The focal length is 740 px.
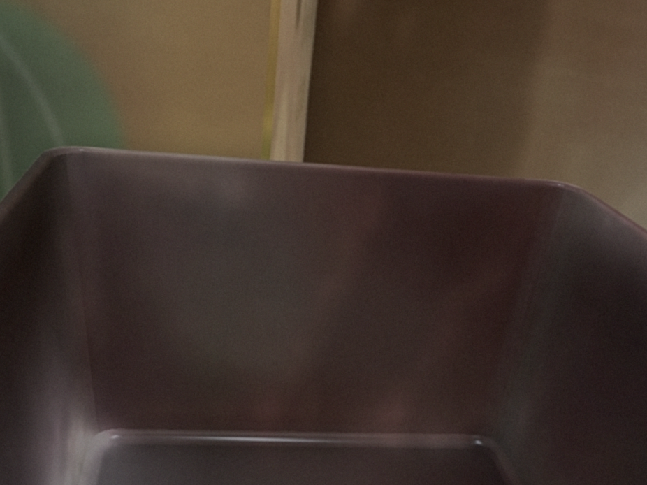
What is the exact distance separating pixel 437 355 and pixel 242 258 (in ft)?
0.147

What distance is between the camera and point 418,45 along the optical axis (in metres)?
0.319

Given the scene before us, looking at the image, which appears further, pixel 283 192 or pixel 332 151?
pixel 332 151

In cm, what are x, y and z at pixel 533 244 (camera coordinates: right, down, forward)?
(4.1, 0.0, 14.6)

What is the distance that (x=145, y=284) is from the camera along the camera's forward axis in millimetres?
137

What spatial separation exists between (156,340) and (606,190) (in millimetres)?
260

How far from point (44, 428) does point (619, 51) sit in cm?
28.9

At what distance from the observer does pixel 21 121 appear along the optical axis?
0.510 feet

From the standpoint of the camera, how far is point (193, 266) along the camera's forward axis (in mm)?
138

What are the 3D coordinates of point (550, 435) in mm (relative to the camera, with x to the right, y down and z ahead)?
(42, 36, 136)

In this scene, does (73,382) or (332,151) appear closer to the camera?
(73,382)

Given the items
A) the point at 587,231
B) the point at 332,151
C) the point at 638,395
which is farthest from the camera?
the point at 332,151

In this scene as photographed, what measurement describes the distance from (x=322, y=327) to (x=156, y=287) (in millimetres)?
33

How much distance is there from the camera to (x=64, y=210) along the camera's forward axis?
0.129 meters

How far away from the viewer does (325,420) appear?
15.0cm

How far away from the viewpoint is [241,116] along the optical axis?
0.152 meters

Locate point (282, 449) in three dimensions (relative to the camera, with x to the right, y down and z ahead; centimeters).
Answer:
(-0.8, 4.1, 14.6)

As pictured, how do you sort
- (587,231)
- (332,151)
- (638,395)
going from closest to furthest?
(638,395) < (587,231) < (332,151)

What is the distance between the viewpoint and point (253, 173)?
13.5 centimetres

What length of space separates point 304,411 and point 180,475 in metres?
0.028

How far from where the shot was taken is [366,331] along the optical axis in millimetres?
146

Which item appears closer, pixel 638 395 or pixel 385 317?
pixel 638 395
